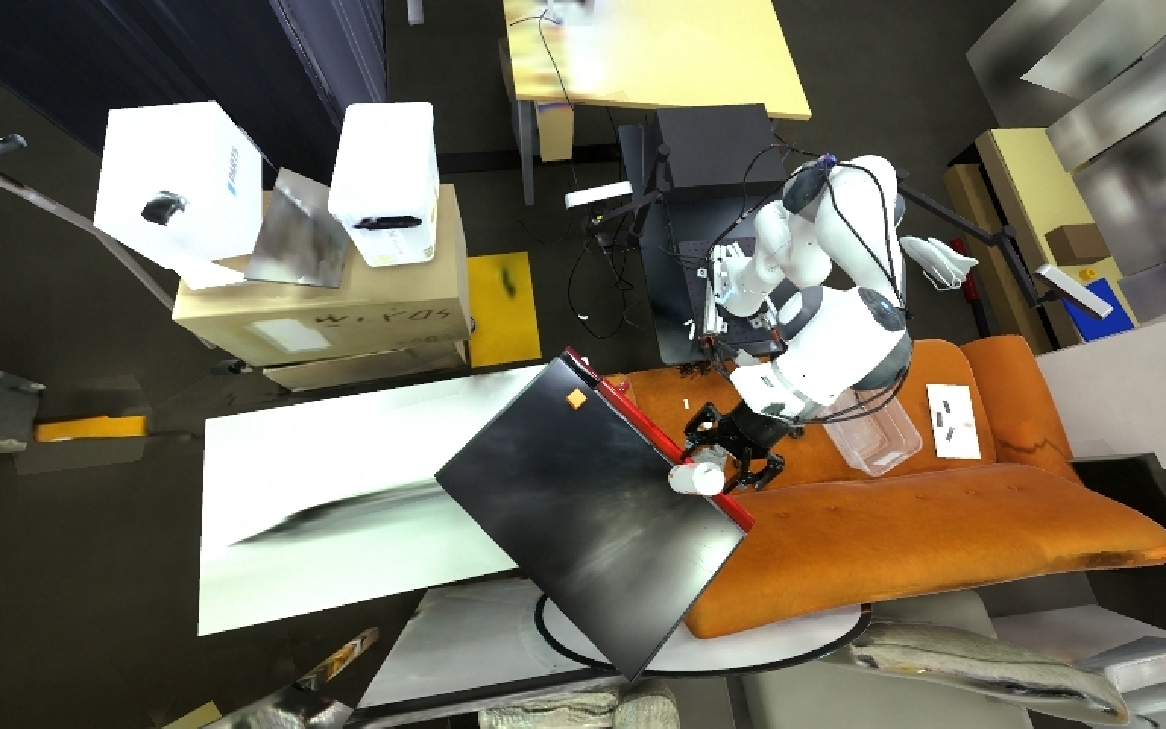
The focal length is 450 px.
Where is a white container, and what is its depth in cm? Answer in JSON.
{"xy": [403, 204], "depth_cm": 121.3}
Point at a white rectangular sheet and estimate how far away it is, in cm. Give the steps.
Position in the image: (967, 432)
Edge pixels: (947, 386), (958, 458)
Span in pixels = sqrt((958 - 947)^2 + (458 - 386)^2) = 73 px
Real span ≈ 29.9 cm
Distance = focal length * real span / span in pixels = 450 * 29.9 / 73 = 184.3 cm
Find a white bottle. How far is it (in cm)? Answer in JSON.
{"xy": [683, 479], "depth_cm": 72.2}
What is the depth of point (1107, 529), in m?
1.378
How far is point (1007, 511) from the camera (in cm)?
146.3
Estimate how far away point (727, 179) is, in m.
1.637
